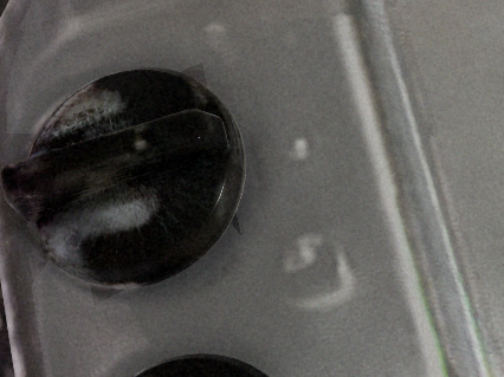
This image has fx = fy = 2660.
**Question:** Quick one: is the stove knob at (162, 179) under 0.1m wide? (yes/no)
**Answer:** yes

